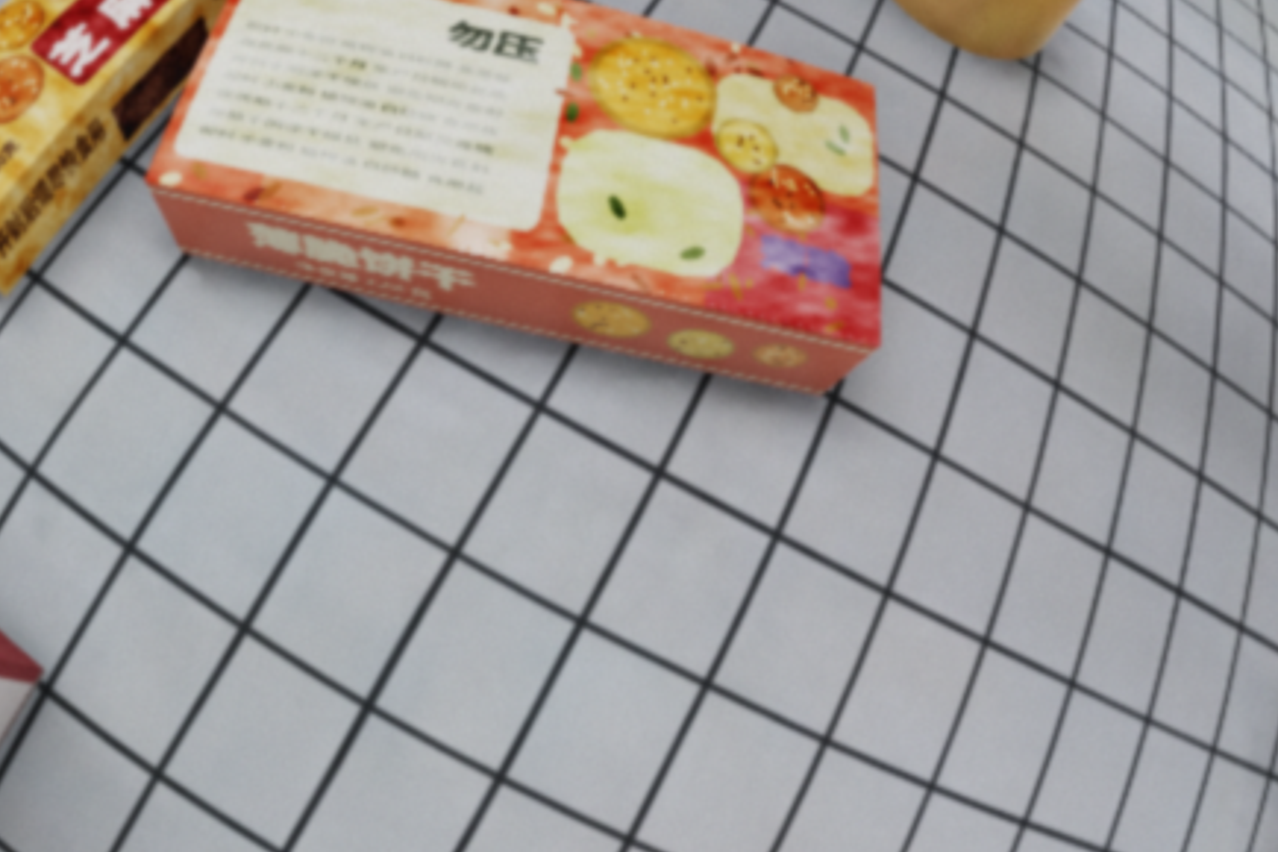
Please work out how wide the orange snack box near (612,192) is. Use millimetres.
approximately 100 mm
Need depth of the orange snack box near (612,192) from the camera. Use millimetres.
approximately 232 mm
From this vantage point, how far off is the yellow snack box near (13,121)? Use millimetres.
approximately 221 mm
